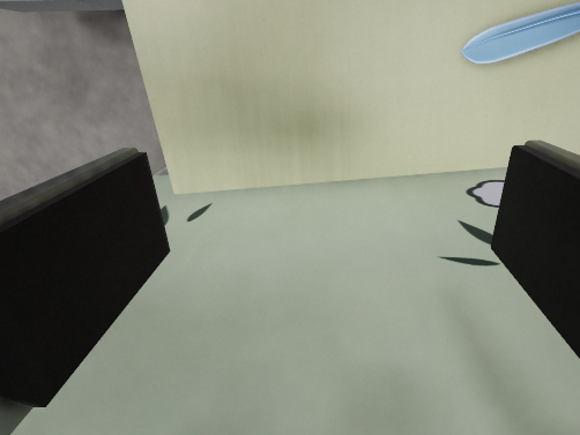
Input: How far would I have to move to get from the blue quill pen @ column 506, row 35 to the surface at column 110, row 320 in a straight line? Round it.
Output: roughly 15 inches
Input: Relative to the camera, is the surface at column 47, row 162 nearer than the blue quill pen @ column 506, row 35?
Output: no
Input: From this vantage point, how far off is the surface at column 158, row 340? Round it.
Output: roughly 7 inches
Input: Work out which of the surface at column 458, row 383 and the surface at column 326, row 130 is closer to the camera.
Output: the surface at column 458, row 383
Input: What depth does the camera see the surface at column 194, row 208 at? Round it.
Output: roughly 15 inches
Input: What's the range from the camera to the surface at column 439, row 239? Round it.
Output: roughly 10 inches
